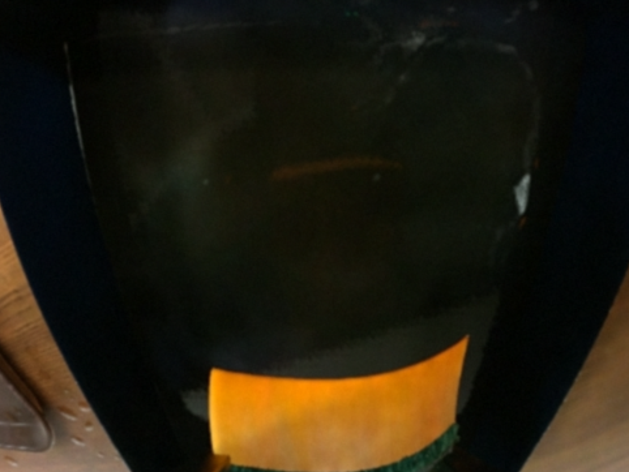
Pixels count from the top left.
The distance between the lens and the spot at [22, 364] is 207 millimetres.
The estimated distance from the spot at [56, 434] to the spot at [240, 244] is 227 millimetres.
Between the spot at [56, 434] and the spot at [240, 244], the greater distance from the camera belongs to the spot at [56, 434].
The depth at the spot at [296, 300] is 163 millimetres.
Along the optical axis, the spot at [273, 262] is offset behind the spot at [172, 112] by 27 millimetres.
The spot at [296, 300] lies at a distance from the spot at [12, 224] of about 104 millimetres.
